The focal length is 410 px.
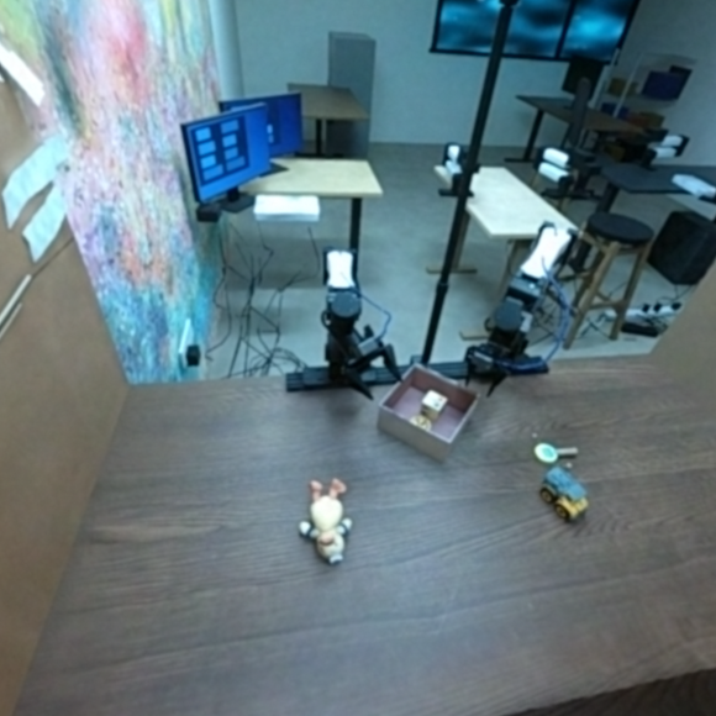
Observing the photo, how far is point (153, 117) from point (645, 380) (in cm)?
188.8

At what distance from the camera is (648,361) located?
1345 millimetres

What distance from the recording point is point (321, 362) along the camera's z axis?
92.65 inches

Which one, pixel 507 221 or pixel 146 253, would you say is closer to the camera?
pixel 146 253

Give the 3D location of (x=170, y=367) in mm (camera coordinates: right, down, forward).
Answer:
(-697, 31, 1539)

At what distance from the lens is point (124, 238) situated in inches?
45.70

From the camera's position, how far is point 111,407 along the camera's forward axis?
3.310 ft

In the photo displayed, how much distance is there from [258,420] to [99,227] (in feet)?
2.013

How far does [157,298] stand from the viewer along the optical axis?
1423mm

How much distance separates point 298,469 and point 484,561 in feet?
1.455

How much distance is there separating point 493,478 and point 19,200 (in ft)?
3.534

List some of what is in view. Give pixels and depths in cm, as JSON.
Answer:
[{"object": "grey container box", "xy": [391, 417], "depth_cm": 100.8}]

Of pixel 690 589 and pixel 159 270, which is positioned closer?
pixel 690 589

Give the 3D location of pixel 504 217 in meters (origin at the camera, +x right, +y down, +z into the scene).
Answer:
(0.775, -0.750, 2.174)

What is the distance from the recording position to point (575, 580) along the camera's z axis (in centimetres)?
82.1

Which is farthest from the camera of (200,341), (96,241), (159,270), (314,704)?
(200,341)

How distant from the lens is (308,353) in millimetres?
2400

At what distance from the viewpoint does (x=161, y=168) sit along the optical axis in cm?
153.7
